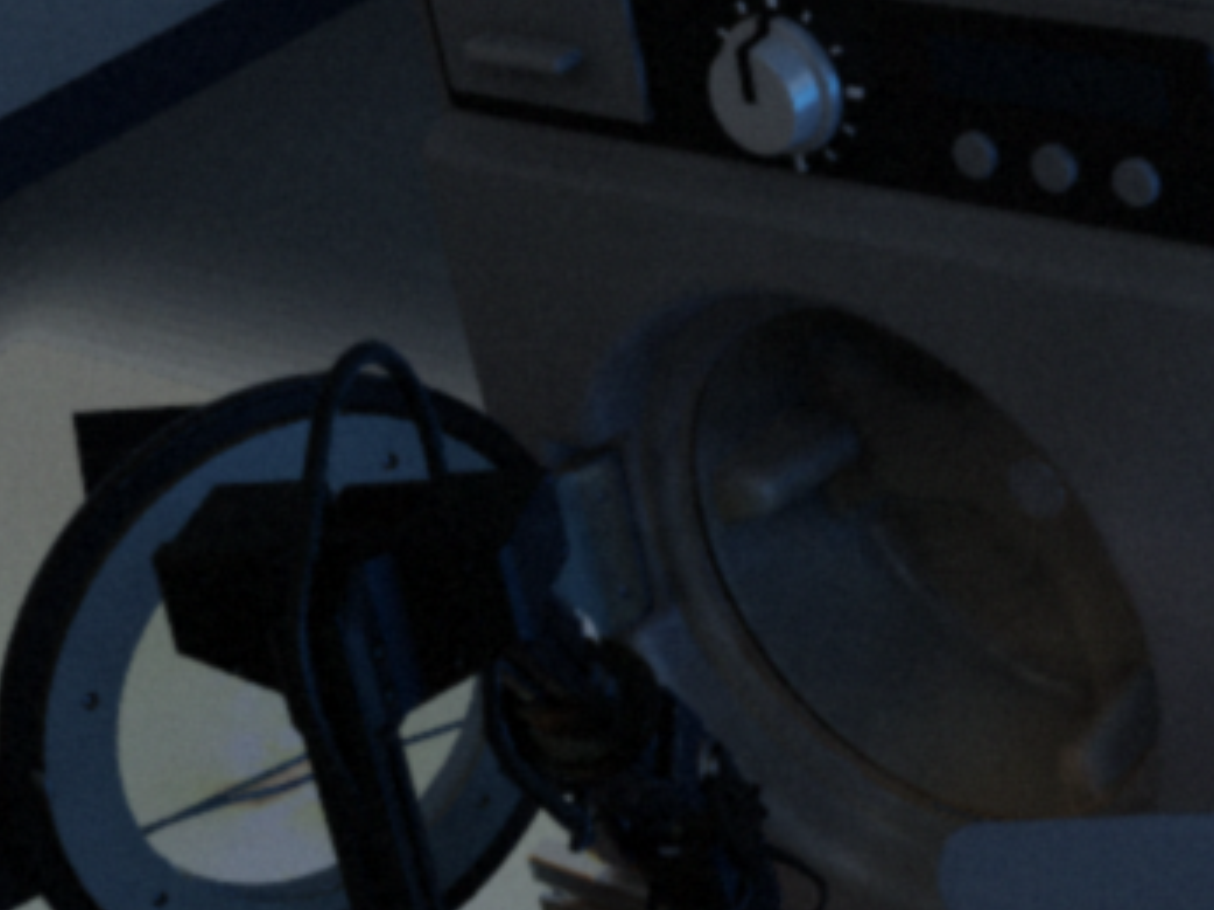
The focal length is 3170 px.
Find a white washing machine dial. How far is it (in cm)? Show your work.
Position in the image: (767, 89)
Opposite edges: (724, 40), (825, 141)
Size in pixels = √((825 − 724)² + (141 − 40)²) = 143 px
True size ≈ 4.8 cm
Distance = focal length × true size / size in pixels = 3170 × 4.8 / 143 = 106.4 cm
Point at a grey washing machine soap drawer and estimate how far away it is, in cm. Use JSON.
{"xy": [498, 12], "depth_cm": 116.1}
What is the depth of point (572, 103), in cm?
116.1
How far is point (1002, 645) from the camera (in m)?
1.346
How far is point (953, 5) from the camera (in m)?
1.027
